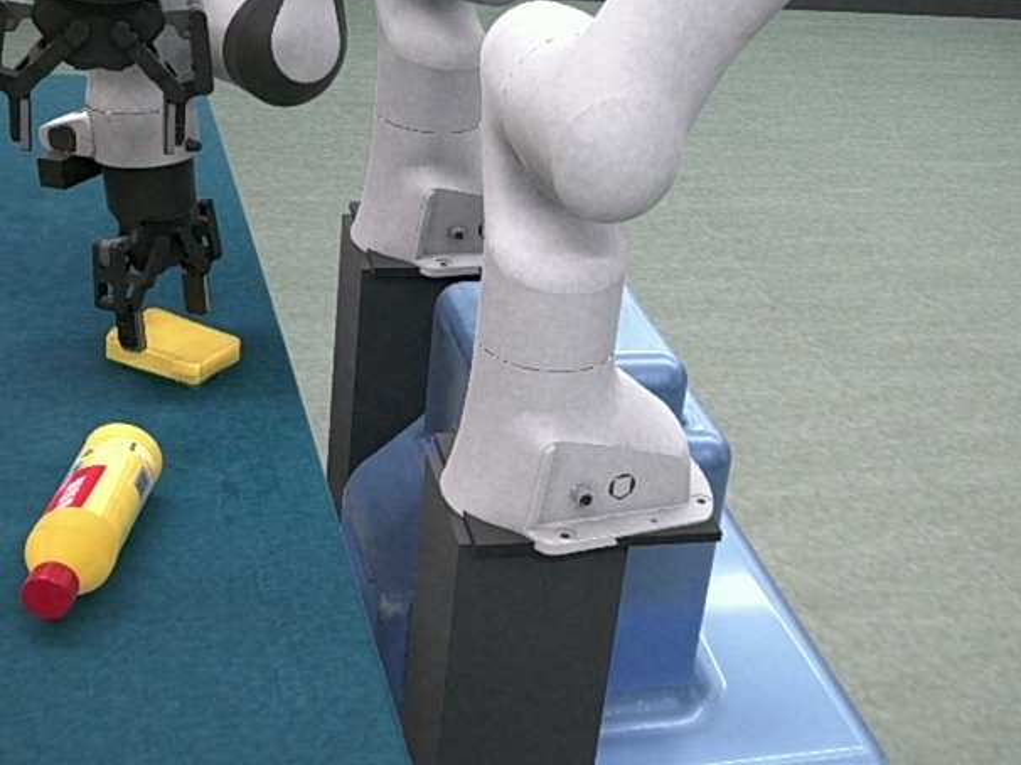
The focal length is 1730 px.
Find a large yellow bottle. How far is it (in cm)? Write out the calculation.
Pixel: (103, 519)
Opposite edges: (59, 487), (132, 523)
Size in pixels = √((132 − 59)² + (523 − 487)²) = 81 px
Physical size ≈ 5.8 cm
Depth = focal length × physical size / size in pixels = 1730 × 5.8 / 81 = 123.9 cm
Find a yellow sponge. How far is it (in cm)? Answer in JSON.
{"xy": [186, 342], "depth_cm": 151.7}
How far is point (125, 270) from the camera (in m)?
1.436
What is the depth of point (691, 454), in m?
1.631
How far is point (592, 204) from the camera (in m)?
1.182
